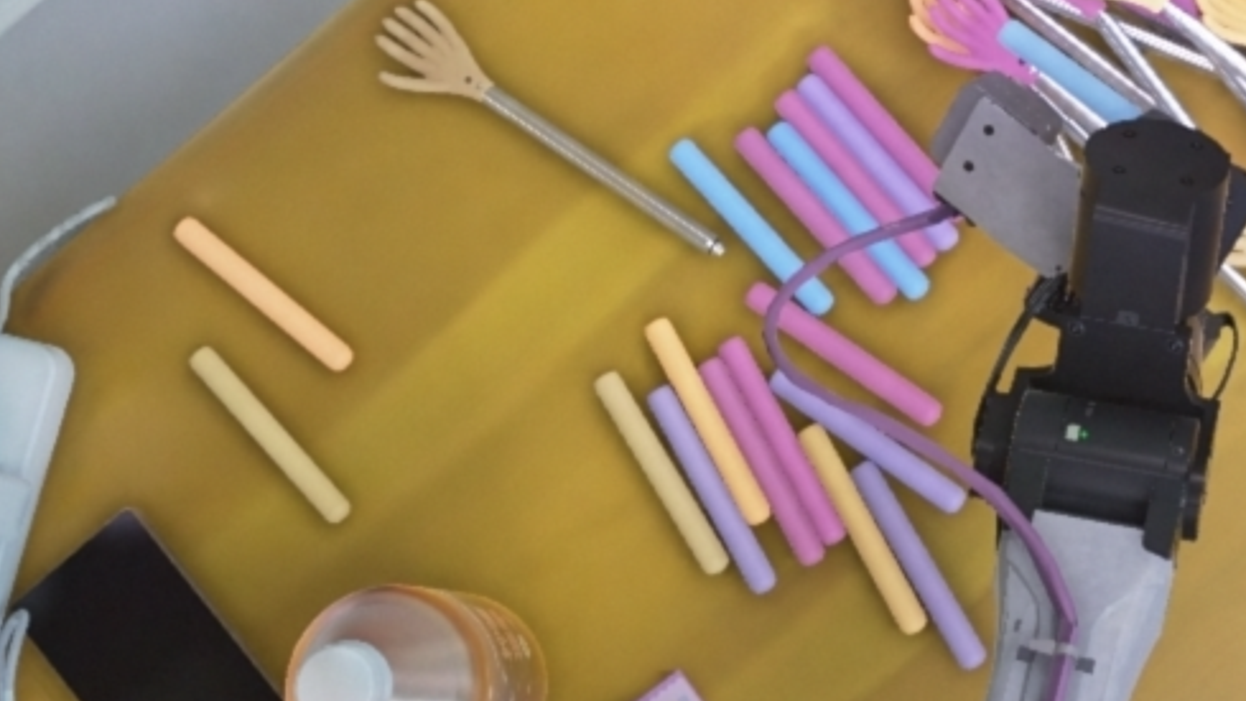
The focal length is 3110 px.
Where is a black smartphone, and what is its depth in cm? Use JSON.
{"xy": [146, 692], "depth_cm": 146.6}
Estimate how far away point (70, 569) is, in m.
1.479
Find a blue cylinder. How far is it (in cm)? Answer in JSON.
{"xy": [1012, 39], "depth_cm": 139.2}
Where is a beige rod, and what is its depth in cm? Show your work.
Location: (296, 467)
Endpoints: (196, 351), (343, 517)
Size in pixels = sqrt((343 - 196)**2 + (517 - 351)**2) = 222 px
Actual size ~ 10.9 cm
Depth = focal length * actual size / size in pixels = 3110 * 10.9 / 222 = 152.7 cm
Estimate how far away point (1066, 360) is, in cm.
118.2
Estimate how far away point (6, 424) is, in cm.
147.8
